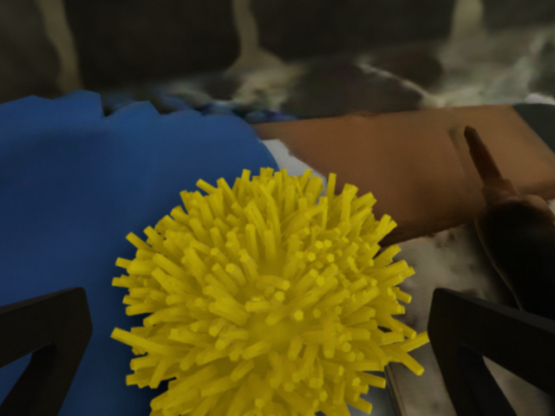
Let me know the depth of the soldering iron seen at [519, 246]. (in centimetres)
It's roughly 12.0 cm from the lens.
Let me know the depth of the yellow pompom seen at [258, 287]. (in centimetres)
It's roughly 10.8 cm from the lens.
Let me know the depth of the point at [88, 69]. (in centimetres)
It's roughly 30.1 cm from the lens.
Let me know the depth of the point at [328, 125]. (in centimetres)
It's roughly 20.2 cm from the lens.
Let me know the depth of the point at [486, 347]. (in centimetres)
It's roughly 6.9 cm from the lens.
Let me know the depth of the point at [379, 76]. (in centimetres)
It's roughly 34.1 cm from the lens.
